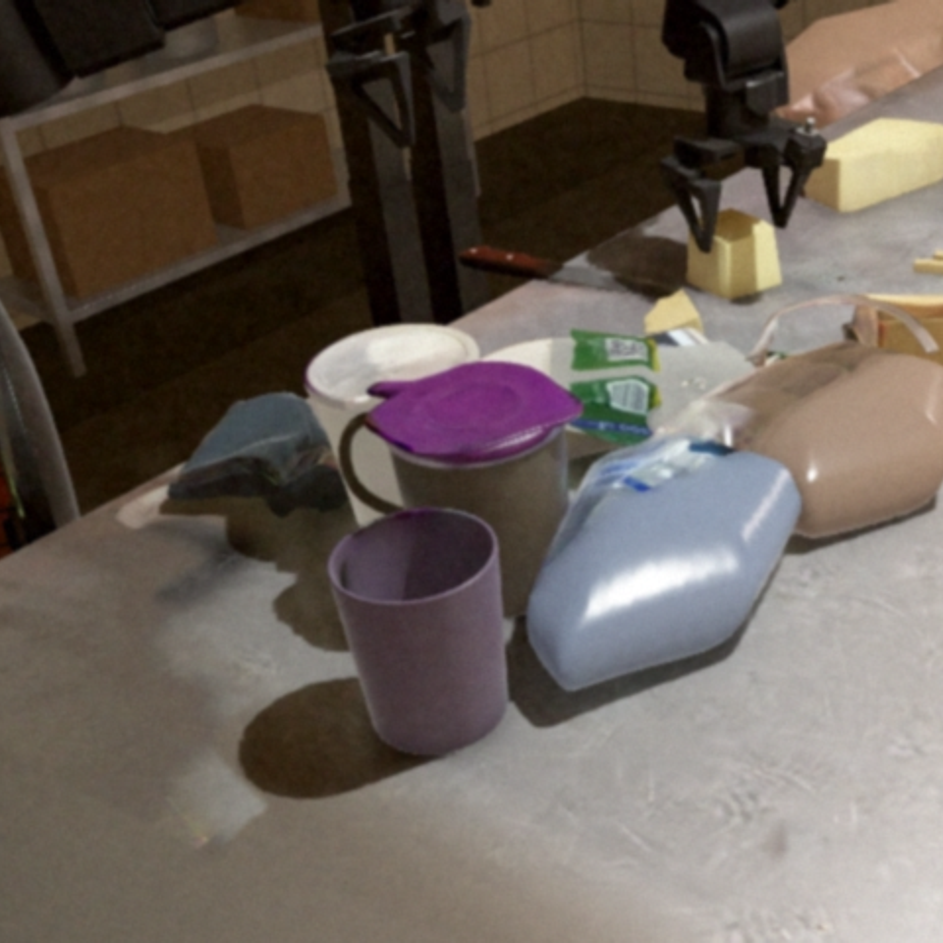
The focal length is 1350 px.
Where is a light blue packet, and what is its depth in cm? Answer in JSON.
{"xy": [639, 600], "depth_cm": 77.8}
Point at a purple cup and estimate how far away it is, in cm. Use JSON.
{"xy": [441, 615], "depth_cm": 70.6}
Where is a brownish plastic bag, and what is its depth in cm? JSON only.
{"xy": [837, 443], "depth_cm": 89.8}
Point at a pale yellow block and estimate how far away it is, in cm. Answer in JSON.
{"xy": [847, 169], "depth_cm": 139.7}
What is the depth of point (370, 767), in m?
0.756
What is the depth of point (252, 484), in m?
0.989
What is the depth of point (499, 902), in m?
0.662
